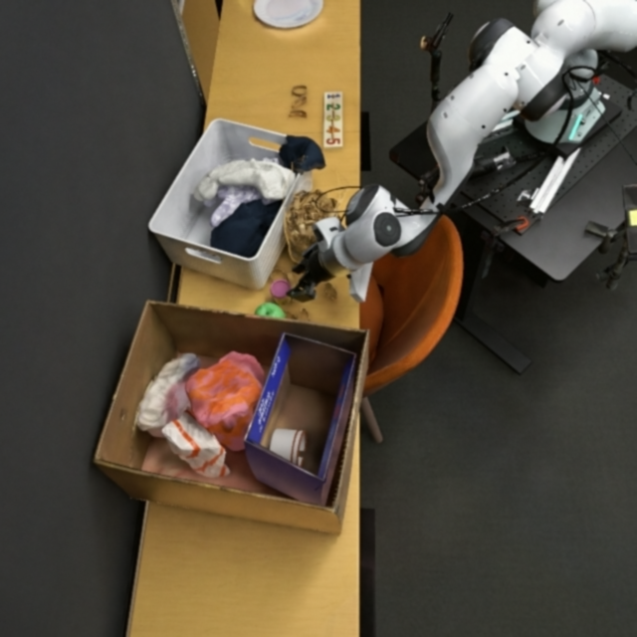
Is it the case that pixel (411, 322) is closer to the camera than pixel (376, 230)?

No.

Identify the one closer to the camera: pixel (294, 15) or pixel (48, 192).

pixel (48, 192)

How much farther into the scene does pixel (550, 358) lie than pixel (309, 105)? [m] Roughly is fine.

0.4

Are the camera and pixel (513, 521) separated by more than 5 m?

No.

